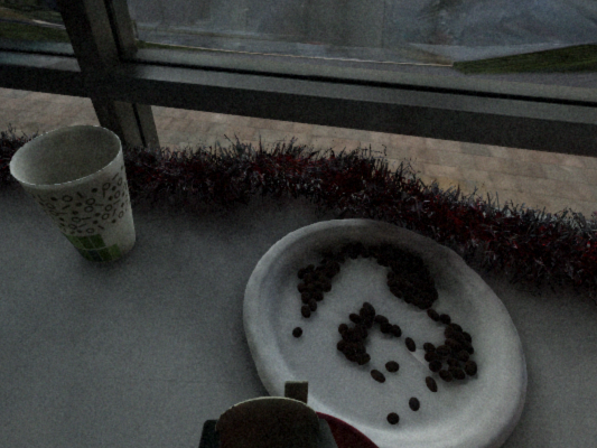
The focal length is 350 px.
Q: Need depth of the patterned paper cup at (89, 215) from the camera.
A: 0.280 meters
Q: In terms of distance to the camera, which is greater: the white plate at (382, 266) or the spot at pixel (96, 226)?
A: The white plate at (382, 266)
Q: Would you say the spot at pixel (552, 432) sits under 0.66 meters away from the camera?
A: Yes
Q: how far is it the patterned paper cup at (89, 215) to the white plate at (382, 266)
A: 0.280 meters
